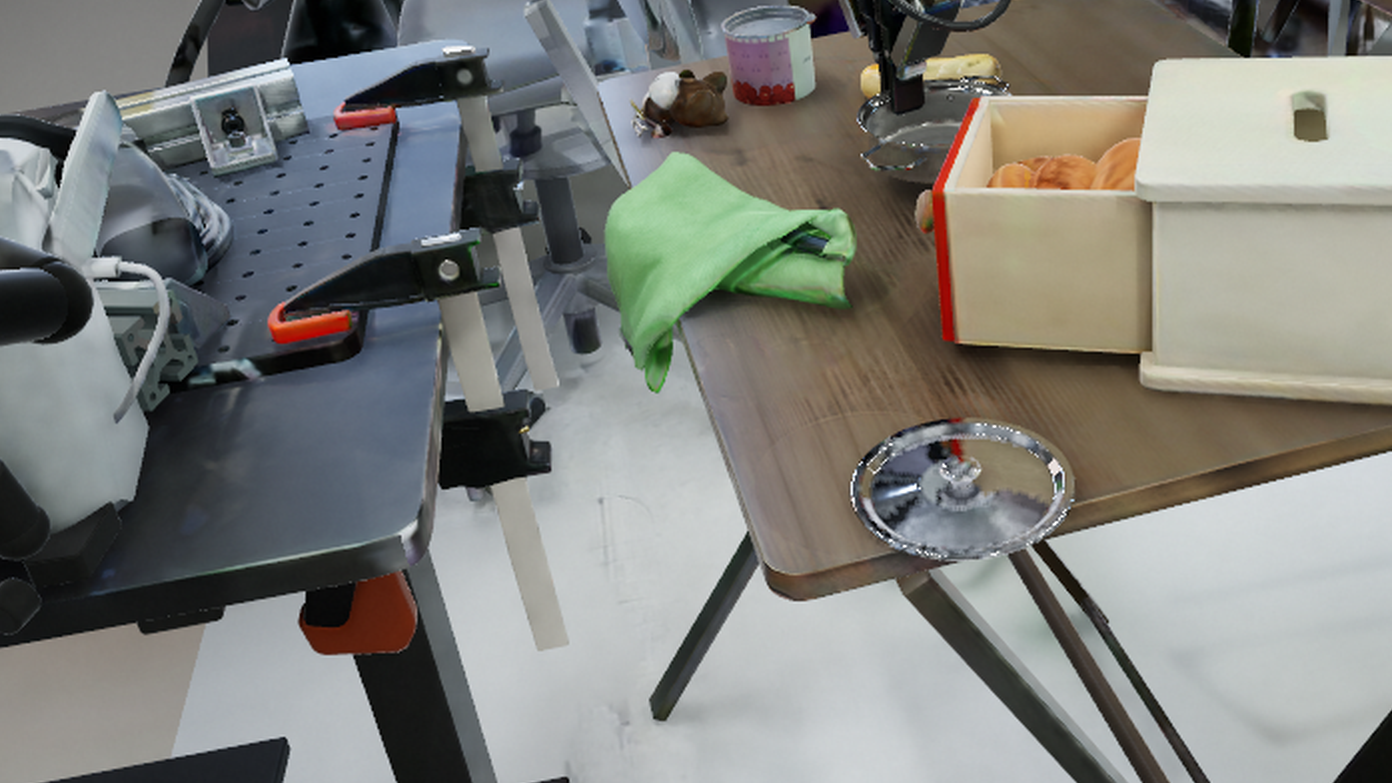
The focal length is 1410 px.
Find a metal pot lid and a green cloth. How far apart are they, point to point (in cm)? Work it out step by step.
Metal pot lid: pixel (971, 498), depth ~ 61.2 cm
Green cloth: pixel (660, 264), depth ~ 82.1 cm
Difference in the image plane ~ 17.8 cm
Depth difference = 82.1 - 61.2 = 20.9 cm
Straight-line distance = sqrt(difference in the image plane**2 + depth difference**2) = sqrt(17.8**2 + 20.9**2) = 27.5 cm
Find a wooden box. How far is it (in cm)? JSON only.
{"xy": [1321, 166], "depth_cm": 61.1}
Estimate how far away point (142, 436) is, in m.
0.615
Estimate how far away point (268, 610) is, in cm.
169.9
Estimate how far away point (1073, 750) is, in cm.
67.3
